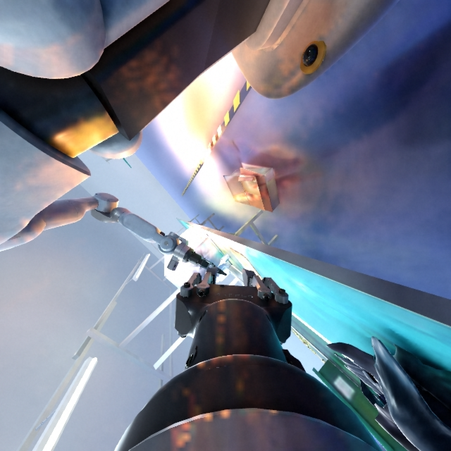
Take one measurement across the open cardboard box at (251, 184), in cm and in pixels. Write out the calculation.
Real size: about 39.3 cm
Endpoints: (251, 168), (251, 205)
Size in the image = 205 - 168 = 37 px
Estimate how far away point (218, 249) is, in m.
1.006
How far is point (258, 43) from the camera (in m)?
0.409
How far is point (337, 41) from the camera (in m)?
0.361
